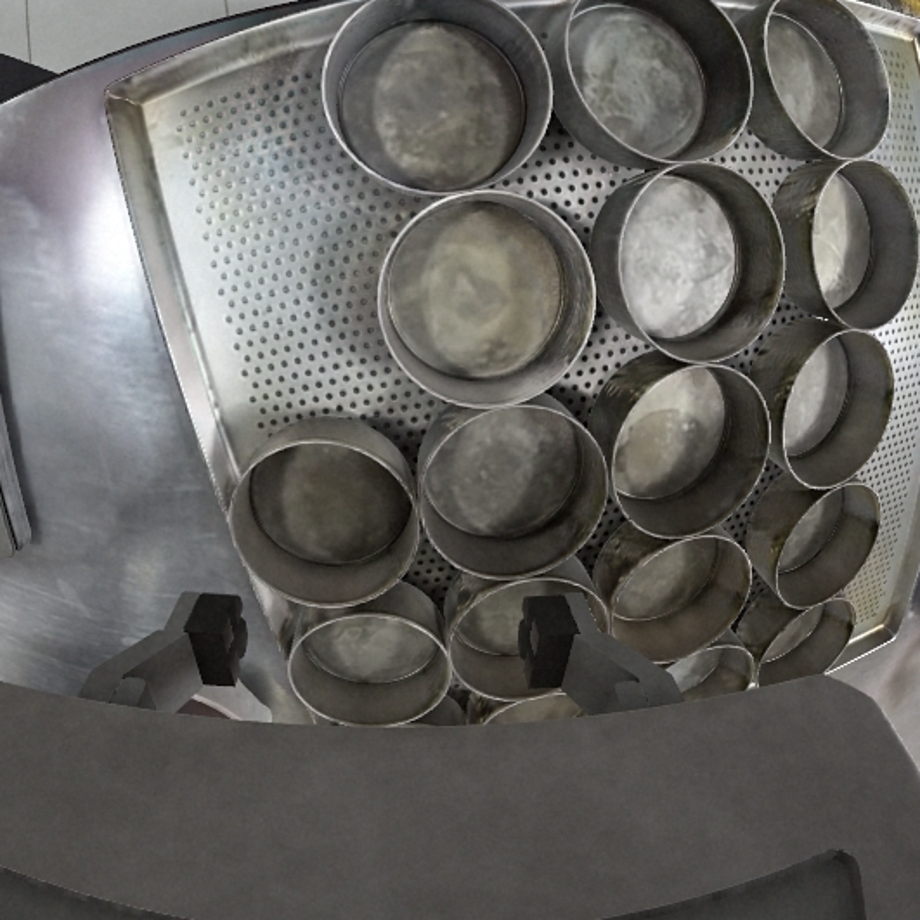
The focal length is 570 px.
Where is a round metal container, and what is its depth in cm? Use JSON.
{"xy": [506, 336], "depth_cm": 18.9}
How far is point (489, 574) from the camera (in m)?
0.19
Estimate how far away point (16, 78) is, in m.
0.45
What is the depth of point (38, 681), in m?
0.26
